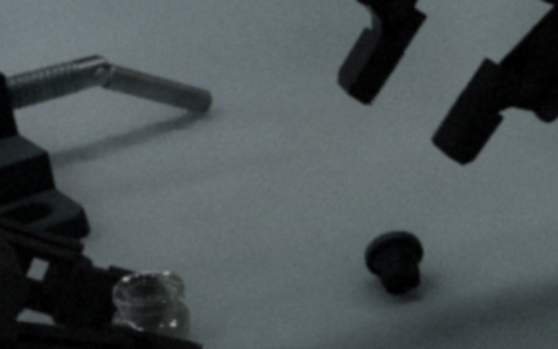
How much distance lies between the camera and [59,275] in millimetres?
352

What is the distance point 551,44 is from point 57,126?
0.248 m

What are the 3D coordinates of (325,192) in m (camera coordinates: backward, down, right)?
(-0.452, 0.007, 0.018)

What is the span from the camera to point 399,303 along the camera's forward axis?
14.89 inches

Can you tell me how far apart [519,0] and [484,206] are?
25.9 cm

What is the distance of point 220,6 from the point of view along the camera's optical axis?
2.203 ft

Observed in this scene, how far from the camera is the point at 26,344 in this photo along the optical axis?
28.7 cm

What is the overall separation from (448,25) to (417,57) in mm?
54

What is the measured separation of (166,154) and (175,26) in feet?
0.548

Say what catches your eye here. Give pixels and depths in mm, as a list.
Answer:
- black rubber stopper (399, 273): 374 mm

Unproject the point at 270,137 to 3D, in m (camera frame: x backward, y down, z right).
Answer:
(-0.501, -0.016, -0.004)

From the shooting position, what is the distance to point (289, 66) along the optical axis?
57.8 cm

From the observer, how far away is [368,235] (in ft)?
1.376

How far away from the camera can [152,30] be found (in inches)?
25.03

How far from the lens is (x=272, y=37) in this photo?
2.032 feet
